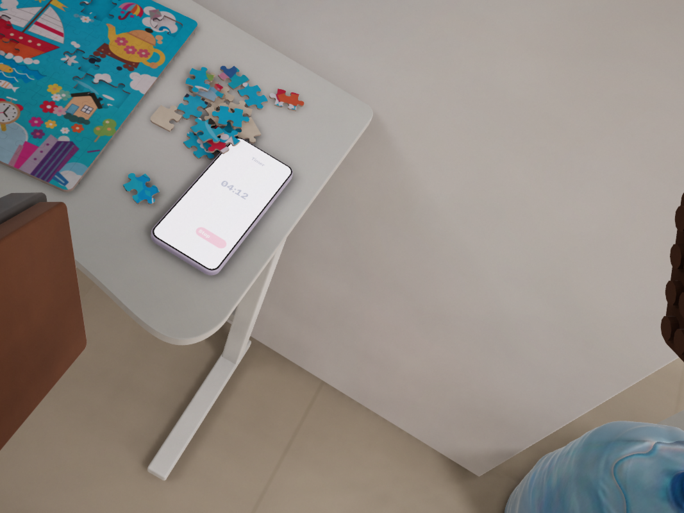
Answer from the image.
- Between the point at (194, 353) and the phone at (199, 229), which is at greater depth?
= point at (194, 353)
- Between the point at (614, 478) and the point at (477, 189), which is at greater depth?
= point at (614, 478)
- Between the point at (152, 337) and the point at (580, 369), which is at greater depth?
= point at (152, 337)
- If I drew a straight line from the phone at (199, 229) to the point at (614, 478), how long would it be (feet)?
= 3
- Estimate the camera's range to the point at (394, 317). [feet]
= 4
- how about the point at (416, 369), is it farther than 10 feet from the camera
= No
